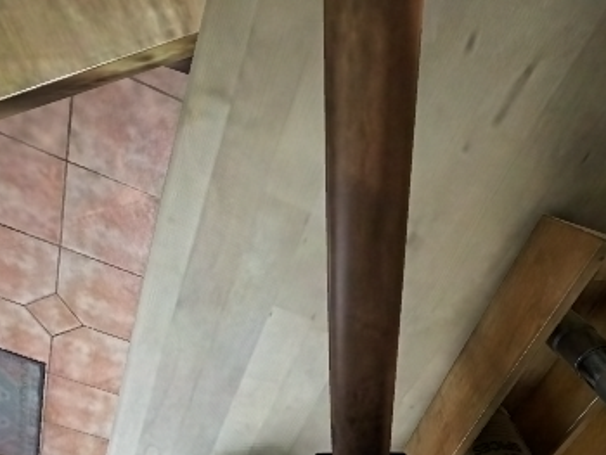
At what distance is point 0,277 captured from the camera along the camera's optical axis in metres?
1.472

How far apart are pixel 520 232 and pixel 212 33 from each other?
0.729 feet

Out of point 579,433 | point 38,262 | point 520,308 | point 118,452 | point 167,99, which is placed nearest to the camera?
point 520,308

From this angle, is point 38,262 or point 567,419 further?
point 38,262

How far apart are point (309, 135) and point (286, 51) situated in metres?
0.045

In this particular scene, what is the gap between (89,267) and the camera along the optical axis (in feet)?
4.551

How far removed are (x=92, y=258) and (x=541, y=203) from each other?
1.563 meters

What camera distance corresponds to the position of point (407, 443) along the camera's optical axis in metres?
0.246

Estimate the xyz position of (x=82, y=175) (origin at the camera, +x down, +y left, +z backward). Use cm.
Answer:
(-17.6, 78.7, -126.9)

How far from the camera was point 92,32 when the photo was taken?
0.956 feet

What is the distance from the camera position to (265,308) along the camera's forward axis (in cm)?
23.1

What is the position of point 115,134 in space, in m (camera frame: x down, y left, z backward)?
(-0.313, 0.632, -1.201)

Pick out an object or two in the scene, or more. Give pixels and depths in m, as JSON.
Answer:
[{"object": "brown wooden utensil", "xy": [378, 33], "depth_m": 0.044}]

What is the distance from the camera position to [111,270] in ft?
4.512

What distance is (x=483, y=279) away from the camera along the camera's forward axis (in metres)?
0.195

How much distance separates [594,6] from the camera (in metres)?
0.146

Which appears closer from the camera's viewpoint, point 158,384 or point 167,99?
point 158,384

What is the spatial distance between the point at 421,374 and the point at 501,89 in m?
0.212
